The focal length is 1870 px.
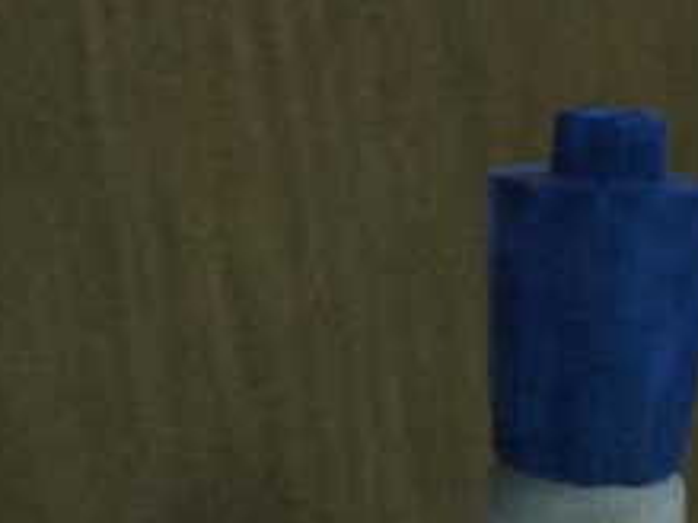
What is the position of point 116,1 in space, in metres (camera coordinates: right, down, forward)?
(-0.030, -0.033, 0.239)

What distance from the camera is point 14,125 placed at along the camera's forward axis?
241 mm

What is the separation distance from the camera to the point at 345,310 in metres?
0.247

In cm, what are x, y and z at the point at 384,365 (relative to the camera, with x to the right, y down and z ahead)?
(0.5, 1.4, 24.9)

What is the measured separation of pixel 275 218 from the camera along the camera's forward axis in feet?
0.802

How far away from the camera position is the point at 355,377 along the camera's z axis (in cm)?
24.9

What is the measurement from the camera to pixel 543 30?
24.1 centimetres

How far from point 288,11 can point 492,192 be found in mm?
98

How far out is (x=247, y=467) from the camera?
250 mm

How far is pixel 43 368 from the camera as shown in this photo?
0.810ft

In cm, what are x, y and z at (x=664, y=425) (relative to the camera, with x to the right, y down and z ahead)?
(2.4, 1.3, 14.5)

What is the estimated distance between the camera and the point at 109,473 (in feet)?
0.820

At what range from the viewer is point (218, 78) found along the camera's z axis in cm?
24.1

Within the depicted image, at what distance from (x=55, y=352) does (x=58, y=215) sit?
0.060 feet
